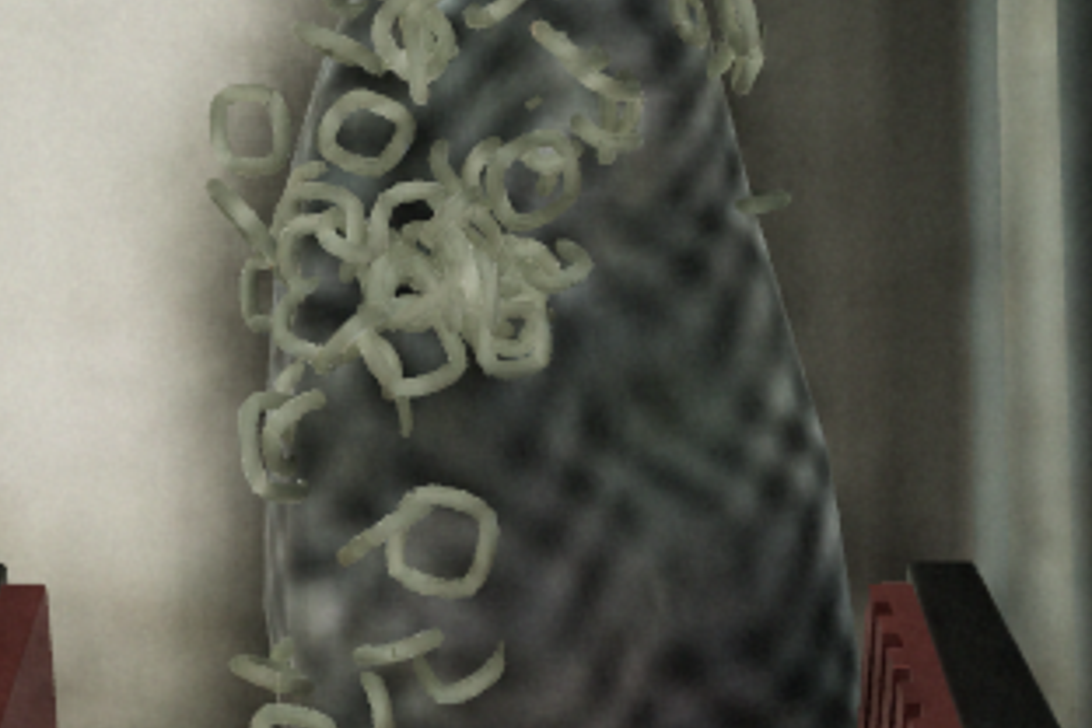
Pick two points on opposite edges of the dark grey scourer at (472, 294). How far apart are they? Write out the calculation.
Actual span: about 4.4 cm
Opposite edges: (242, 296), (780, 293)
Apparent span = sqrt((780 - 242)^2 + (296 - 293)^2) = 538 px
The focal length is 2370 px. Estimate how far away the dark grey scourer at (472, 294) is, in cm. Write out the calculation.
Distance = focal length * actual span / apparent span = 2370 * 4.4 / 538 = 19.4 cm
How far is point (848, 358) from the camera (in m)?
0.223
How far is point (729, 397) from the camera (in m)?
0.189
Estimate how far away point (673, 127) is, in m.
0.191
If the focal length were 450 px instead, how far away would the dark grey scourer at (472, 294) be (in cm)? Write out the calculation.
Distance = focal length * actual span / apparent span = 450 * 4.4 / 538 = 3.7 cm
